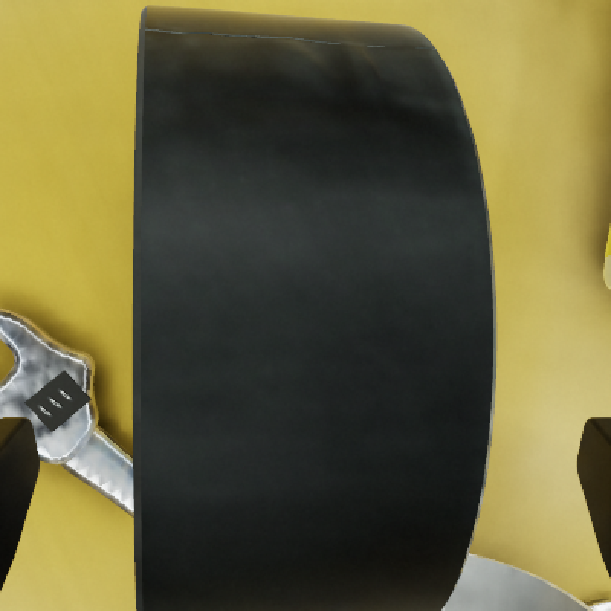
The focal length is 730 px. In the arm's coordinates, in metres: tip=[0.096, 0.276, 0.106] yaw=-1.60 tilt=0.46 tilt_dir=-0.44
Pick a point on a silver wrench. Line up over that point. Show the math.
Silver wrench: pixel (61, 419)
Spot straight below the gripper: (298, 433)
Offset right in the image ≈ -0.050 m
Offset up in the image ≈ -0.012 m
Image right, in the arm's axes = (cos(yaw), sin(yaw)) = (cos(-1.60), sin(-1.60)) = (-0.029, -1.000)
Image up, in the arm's axes = (-sin(yaw), cos(yaw)) = (1.000, -0.029)
Move = offset right · image right + offset up · image up = -0.050 · (-0.029, -1.000) + (-0.012) · (1.000, -0.029) = (-0.011, 0.050) m
Goal = tip + move = (0.096, 0.276) + (-0.011, 0.050) = (0.085, 0.326) m
Length of the move = √((-0.011)² + 0.050²) = 0.051 m
Lined up to begin with (within 0.02 m)? 0.051 ≥ 0.02, so no
